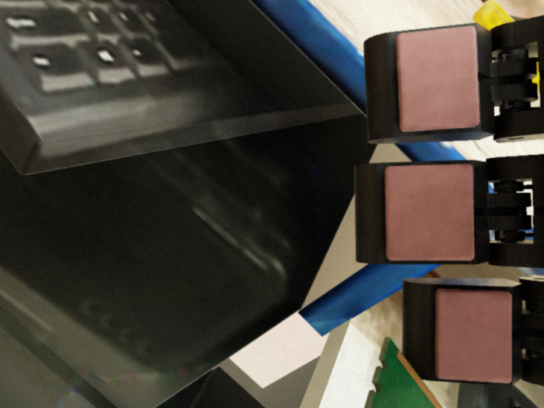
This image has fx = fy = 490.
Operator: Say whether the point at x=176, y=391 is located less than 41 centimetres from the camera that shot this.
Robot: Yes
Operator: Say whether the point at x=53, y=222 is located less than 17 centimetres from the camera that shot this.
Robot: No
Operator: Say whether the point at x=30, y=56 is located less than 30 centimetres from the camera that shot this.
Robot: Yes
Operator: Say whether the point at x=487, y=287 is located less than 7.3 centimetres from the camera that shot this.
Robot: No
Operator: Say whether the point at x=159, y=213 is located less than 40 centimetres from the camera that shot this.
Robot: Yes
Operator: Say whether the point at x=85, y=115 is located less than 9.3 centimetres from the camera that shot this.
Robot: No
